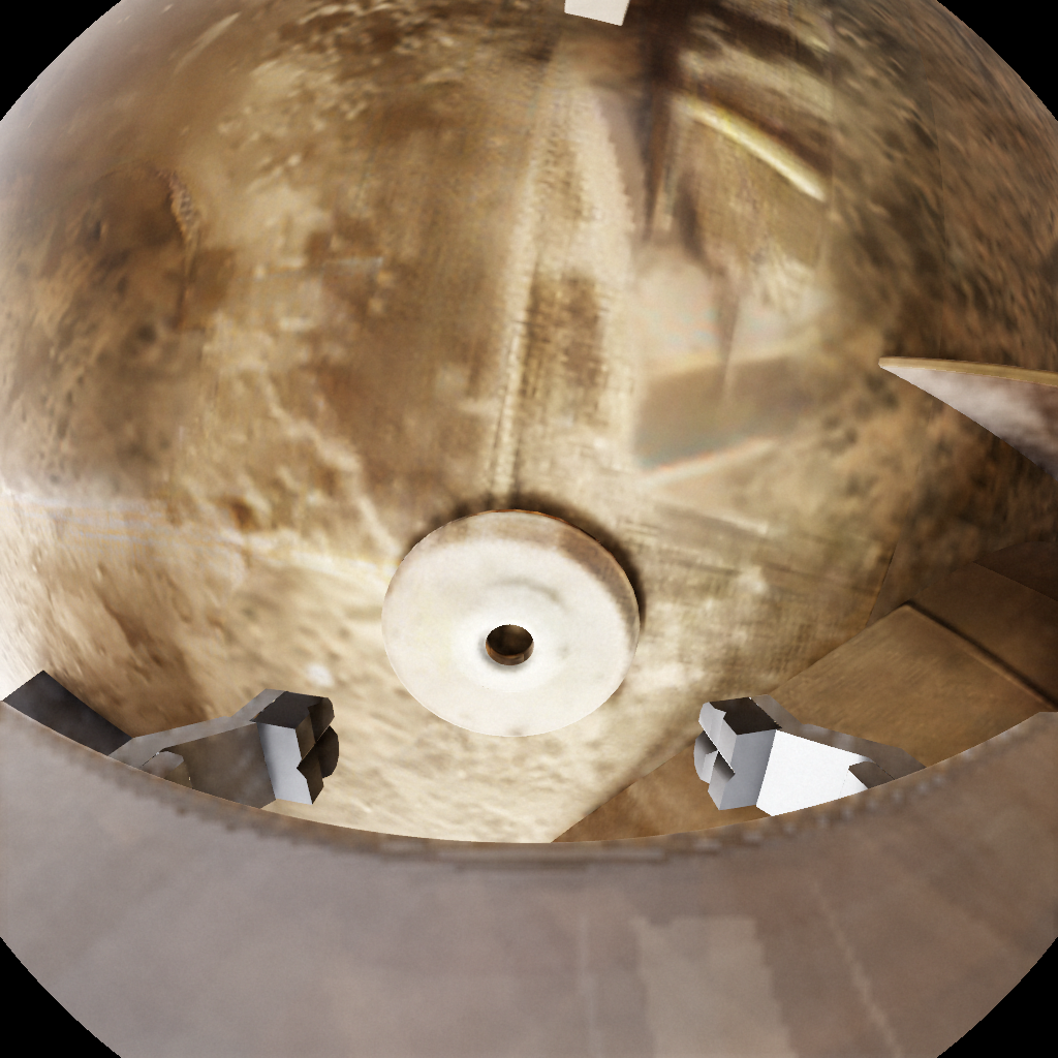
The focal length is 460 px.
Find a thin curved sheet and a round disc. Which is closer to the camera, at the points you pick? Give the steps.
Thin curved sheet: at (1028, 400), depth ≈ 6.0 cm
Round disc: at (564, 685), depth ≈ 12.6 cm
Comparison: 6.0 < 12.6
Answer: thin curved sheet
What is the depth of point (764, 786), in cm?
7.0
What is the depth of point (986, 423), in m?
0.10
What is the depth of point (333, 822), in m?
0.15
